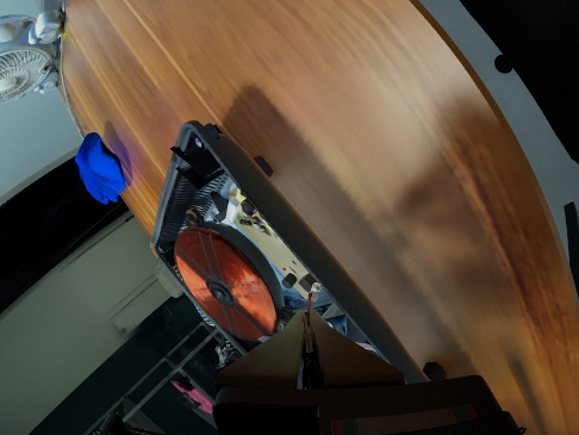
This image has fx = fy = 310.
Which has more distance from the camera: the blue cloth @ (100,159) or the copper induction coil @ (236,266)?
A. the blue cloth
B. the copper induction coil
A. the blue cloth
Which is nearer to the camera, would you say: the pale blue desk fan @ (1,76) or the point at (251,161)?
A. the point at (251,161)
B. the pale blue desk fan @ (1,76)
A. the point at (251,161)
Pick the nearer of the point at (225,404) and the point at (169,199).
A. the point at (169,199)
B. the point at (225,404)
B. the point at (225,404)
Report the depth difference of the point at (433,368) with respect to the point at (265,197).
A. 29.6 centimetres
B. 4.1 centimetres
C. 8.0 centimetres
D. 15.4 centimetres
B. 4.1 centimetres
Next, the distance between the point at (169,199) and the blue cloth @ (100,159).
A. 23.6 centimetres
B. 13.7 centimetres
A. 23.6 centimetres
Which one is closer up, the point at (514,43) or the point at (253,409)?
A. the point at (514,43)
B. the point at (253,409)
B. the point at (253,409)
